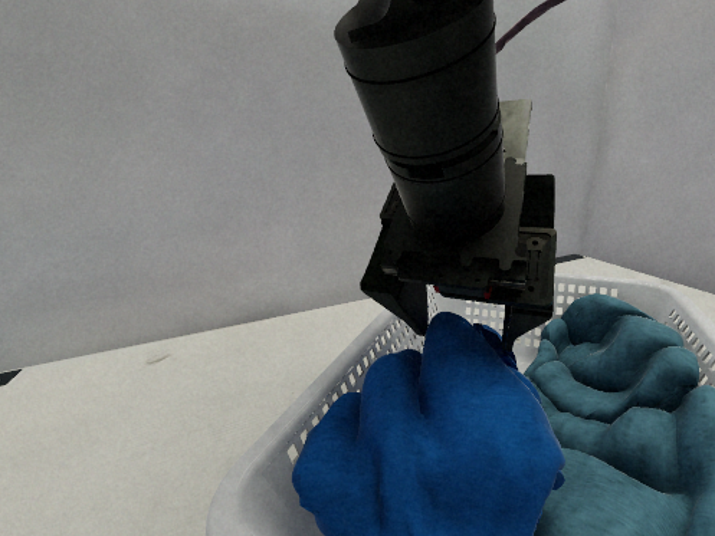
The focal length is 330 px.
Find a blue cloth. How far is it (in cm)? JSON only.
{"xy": [415, 476], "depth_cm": 14.4}
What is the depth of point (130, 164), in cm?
43.8
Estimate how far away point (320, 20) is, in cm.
48.4
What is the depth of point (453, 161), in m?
0.139
